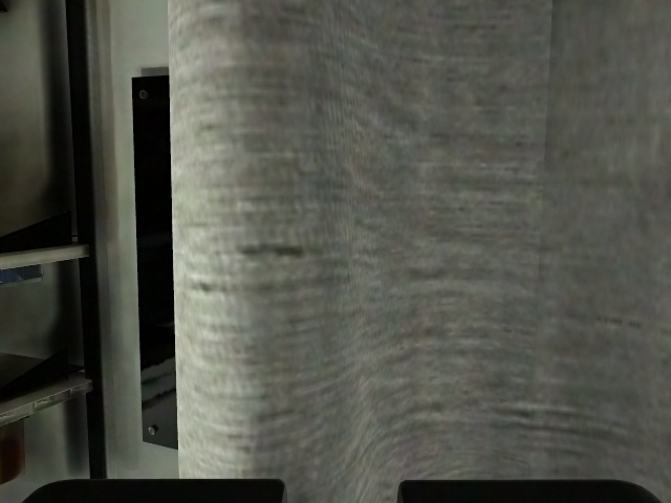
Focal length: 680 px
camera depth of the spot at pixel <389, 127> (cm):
19.1
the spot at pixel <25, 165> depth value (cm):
178.9
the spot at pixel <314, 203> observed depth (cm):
15.4
